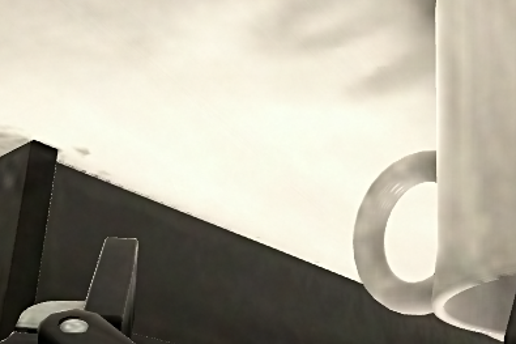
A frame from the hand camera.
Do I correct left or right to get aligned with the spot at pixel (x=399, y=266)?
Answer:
Right
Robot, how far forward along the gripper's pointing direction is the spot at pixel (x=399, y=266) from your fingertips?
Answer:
211 millimetres
